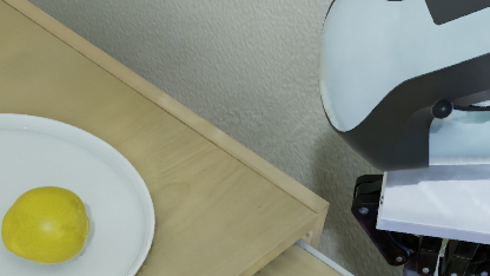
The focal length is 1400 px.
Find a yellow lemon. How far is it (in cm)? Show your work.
Position in the image: (63, 215)
Opposite edges: (1, 225), (90, 225)
Size in pixels = 90 − 1 = 89 px
True size ≈ 7.7 cm
Depth = focal length × true size / size in pixels = 1400 × 7.7 / 89 = 121.1 cm
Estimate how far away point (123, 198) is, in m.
1.295
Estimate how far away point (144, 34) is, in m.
1.555
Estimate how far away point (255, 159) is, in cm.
135.5
